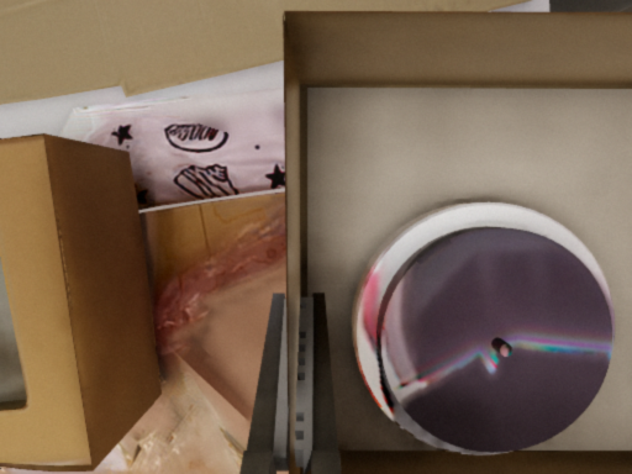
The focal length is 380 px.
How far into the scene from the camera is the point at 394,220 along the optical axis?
14.7 cm

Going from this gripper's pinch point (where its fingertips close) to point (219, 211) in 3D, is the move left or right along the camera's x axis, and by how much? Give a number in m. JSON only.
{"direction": "left", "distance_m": 0.057}

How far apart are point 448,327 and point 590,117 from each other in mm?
94

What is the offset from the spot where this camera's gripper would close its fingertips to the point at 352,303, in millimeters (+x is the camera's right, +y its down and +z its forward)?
(20, 4, 34)

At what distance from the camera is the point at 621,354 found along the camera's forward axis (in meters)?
0.158

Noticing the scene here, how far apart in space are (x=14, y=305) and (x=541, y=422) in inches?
8.90

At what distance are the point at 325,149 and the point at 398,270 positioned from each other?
0.169ft

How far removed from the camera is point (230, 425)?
0.279 m

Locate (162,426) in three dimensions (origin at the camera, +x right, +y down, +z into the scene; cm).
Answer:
(-11.3, 13.9, 28.3)

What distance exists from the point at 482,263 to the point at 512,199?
0.039 meters

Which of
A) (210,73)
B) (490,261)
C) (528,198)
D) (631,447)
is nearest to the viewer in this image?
(490,261)

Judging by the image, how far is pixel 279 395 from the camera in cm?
9.4

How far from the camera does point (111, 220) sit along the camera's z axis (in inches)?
8.63

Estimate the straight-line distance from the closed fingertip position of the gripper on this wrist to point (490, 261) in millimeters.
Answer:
63

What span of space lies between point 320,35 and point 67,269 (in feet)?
0.538

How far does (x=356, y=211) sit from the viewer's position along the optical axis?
0.147 meters

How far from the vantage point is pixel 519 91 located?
0.139 metres

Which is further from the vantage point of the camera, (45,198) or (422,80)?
(45,198)

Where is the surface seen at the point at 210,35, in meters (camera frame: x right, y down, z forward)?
(-0.070, -0.134, 0.255)

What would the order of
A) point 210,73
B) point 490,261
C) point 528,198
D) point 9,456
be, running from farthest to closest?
point 210,73
point 9,456
point 528,198
point 490,261

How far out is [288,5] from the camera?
25.1cm

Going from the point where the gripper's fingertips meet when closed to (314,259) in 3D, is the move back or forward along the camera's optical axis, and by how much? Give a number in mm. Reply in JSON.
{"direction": "forward", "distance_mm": 30}

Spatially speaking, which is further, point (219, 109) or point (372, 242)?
point (219, 109)

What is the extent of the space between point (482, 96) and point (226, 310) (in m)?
0.206

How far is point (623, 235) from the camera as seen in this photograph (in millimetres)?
148

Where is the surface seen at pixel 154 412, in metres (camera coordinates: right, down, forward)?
(-0.117, 0.128, 0.279)

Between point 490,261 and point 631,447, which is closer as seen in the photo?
point 490,261
